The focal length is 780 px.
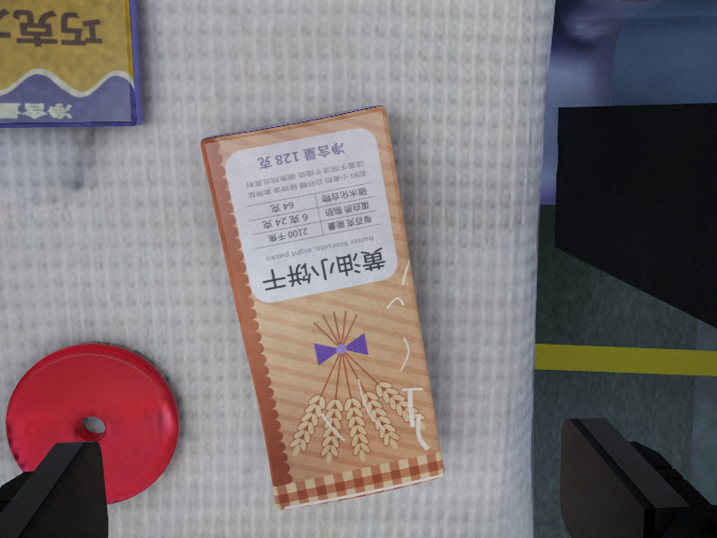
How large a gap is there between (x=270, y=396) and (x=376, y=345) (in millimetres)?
60

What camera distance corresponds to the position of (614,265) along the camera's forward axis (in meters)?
0.653

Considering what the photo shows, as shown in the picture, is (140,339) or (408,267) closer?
(408,267)

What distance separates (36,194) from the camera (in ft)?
1.396

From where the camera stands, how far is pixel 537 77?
43.2cm

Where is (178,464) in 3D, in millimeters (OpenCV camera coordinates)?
(-106, 115, 461)

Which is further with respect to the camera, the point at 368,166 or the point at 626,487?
the point at 368,166

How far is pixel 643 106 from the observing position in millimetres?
589

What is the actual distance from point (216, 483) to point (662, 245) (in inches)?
13.84

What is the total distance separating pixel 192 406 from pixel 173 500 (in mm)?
60

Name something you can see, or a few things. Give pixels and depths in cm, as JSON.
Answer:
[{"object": "orange cookie box", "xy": [291, 301], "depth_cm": 39.1}]

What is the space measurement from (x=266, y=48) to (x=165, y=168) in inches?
3.35

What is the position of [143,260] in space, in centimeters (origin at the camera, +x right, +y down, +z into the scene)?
(-12.0, -0.5, 43.7)

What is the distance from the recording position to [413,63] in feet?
1.399

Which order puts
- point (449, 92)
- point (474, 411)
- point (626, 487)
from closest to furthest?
point (626, 487)
point (449, 92)
point (474, 411)

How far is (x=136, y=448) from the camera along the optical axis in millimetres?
443

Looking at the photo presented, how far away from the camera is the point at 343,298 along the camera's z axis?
1.289 ft

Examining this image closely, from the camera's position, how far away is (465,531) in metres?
0.483
